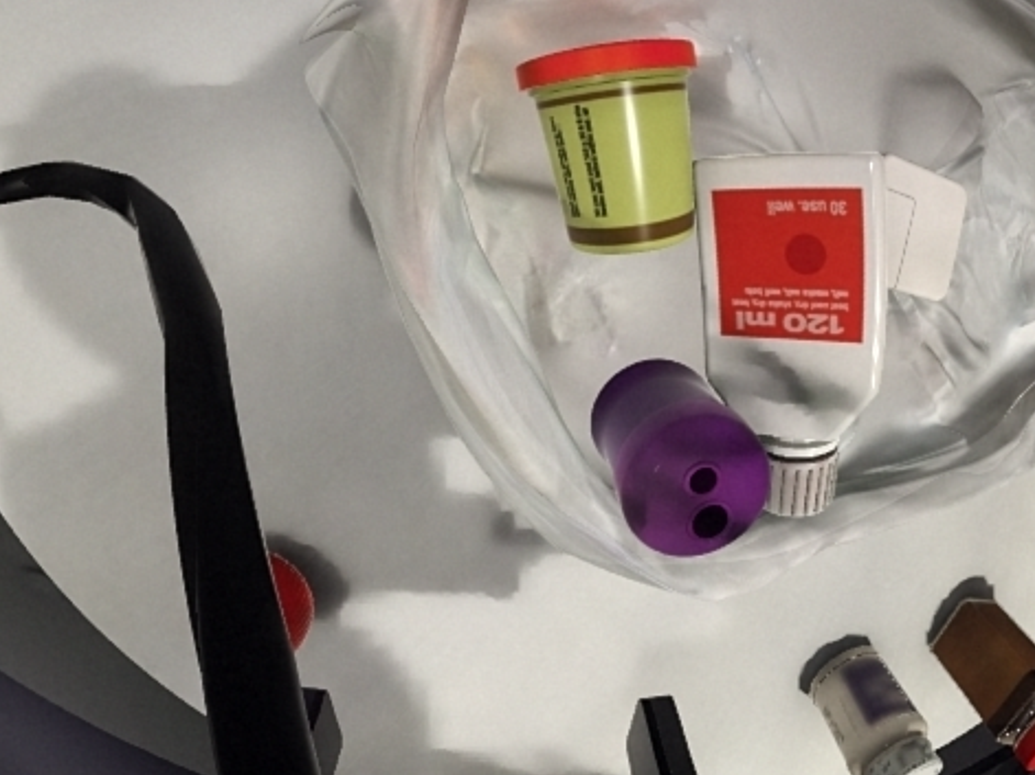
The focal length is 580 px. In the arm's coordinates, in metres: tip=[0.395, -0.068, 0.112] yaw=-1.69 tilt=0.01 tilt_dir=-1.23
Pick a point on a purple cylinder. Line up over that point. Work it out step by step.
Purple cylinder: at (627, 391)
Spot straight below the gripper: (488, 490)
Gap right in the picture ~ 0.046 m
Gap up in the picture ~ 0.046 m
Picture right, in the arm's axes = (cos(yaw), sin(yaw)) = (cos(-1.69), sin(-1.69)) = (-0.119, -0.993)
Picture up, in the arm's axes = (-sin(yaw), cos(yaw)) = (0.993, -0.119)
Move = gap right * picture right + gap up * picture up = 0.046 * (-0.119, -0.993) + 0.046 * (0.993, -0.119) = (0.040, -0.051) m
New position = tip + move = (0.395, -0.068) + (0.040, -0.051) = (0.435, -0.119) m
Distance to move = sqrt(0.040**2 + (-0.051)**2) = 0.065 m
Lined up before moving (within 0.02 m)? 0.065 >= 0.02, so no
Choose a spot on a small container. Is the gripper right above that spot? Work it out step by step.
Small container: at (877, 703)
Spot straight below the gripper: (488, 490)
Gap right in the picture ~ 0.189 m
Gap up in the picture ~ -0.110 m
Picture right, in the arm's axes = (cos(yaw), sin(yaw)) = (cos(-1.69), sin(-1.69)) = (-0.119, -0.993)
Picture up, in the arm's axes = (-sin(yaw), cos(yaw)) = (0.993, -0.119)
Move = gap right * picture right + gap up * picture up = 0.189 * (-0.119, -0.993) + (-0.110) * (0.993, -0.119) = (-0.132, -0.175) m
New position = tip + move = (0.395, -0.068) + (-0.132, -0.175) = (0.263, -0.243) m
Distance to move = sqrt((-0.132)**2 + (-0.175)**2) = 0.219 m
Lined up (within 0.02 m)? 0.219 >= 0.02, so no
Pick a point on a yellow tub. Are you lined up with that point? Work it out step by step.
Yellow tub: at (625, 165)
Spot straight below the gripper: (488, 490)
Gap right in the picture ~ 0.037 m
Gap up in the picture ~ 0.115 m
Picture right, in the arm's axes = (cos(yaw), sin(yaw)) = (cos(-1.69), sin(-1.69)) = (-0.119, -0.993)
Picture up, in the arm's axes = (-sin(yaw), cos(yaw)) = (0.993, -0.119)
Move = gap right * picture right + gap up * picture up = 0.037 * (-0.119, -0.993) + 0.115 * (0.993, -0.119) = (0.110, -0.050) m
New position = tip + move = (0.395, -0.068) + (0.110, -0.050) = (0.505, -0.118) m
Distance to move = sqrt(0.110**2 + (-0.050)**2) = 0.121 m
Lined up (within 0.02 m)? 0.121 >= 0.02, so no
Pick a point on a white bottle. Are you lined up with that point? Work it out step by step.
White bottle: at (818, 216)
Spot straight below the gripper: (488, 490)
Gap right in the picture ~ 0.089 m
Gap up in the picture ~ 0.106 m
Picture right, in the arm's axes = (cos(yaw), sin(yaw)) = (cos(-1.69), sin(-1.69)) = (-0.119, -0.993)
Picture up, in the arm's axes = (-sin(yaw), cos(yaw)) = (0.993, -0.119)
Move = gap right * picture right + gap up * picture up = 0.089 * (-0.119, -0.993) + 0.106 * (0.993, -0.119) = (0.095, -0.101) m
New position = tip + move = (0.395, -0.068) + (0.095, -0.101) = (0.490, -0.169) m
Distance to move = sqrt(0.095**2 + (-0.101)**2) = 0.139 m
Lined up (within 0.02 m)? 0.139 >= 0.02, so no
